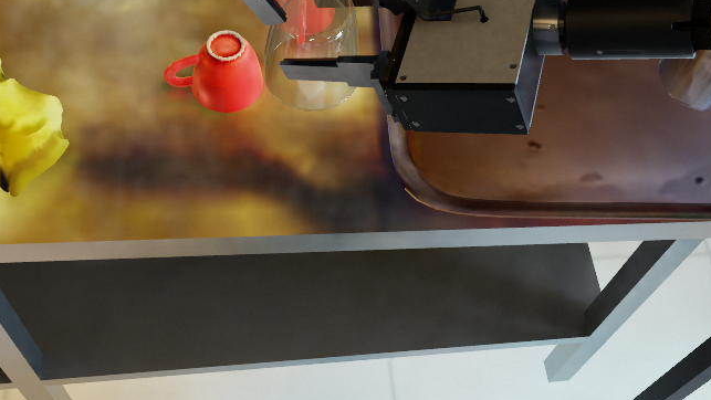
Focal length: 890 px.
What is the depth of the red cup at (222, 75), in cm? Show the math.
Real size: about 6.8 cm
Edges: (194, 96), (255, 53)
Size in the image = sqrt((255 - 194)^2 + (96 - 53)^2) = 75 px
Distance = focal length * real size / size in the image = 890 * 6.8 / 75 = 80.7 cm
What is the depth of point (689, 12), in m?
0.512
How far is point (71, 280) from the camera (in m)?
1.246
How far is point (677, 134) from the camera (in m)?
0.811
